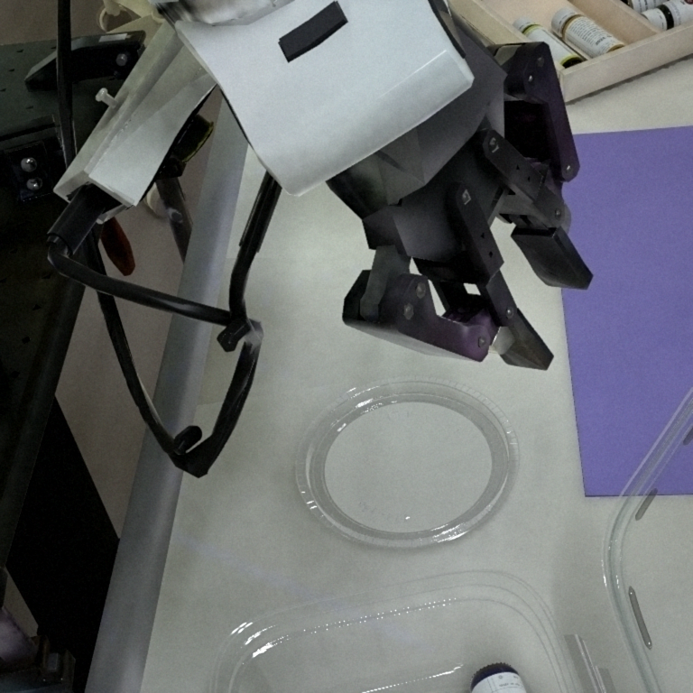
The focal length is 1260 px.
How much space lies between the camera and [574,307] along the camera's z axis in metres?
0.774

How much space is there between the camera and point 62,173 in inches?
35.44

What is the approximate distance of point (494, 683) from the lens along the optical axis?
572 mm

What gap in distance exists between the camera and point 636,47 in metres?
0.919

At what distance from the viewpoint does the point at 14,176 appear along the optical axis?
87.5 cm

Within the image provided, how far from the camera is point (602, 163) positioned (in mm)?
873

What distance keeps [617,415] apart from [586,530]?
81 millimetres

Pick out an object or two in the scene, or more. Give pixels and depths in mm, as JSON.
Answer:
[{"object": "clear lid", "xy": [425, 428], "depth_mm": 719}]

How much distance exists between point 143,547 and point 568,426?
0.246 m

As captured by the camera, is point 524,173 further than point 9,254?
No

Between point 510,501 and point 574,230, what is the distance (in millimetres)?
226

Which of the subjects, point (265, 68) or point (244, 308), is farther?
point (244, 308)

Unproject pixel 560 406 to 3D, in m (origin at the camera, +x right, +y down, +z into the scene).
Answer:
(0.123, 0.034, 0.721)

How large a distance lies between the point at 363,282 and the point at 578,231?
39.8 cm

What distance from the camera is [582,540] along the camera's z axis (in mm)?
653

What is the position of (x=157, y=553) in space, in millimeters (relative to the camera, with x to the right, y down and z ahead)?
(-103, 113, 684)

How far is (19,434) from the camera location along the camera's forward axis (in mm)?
727
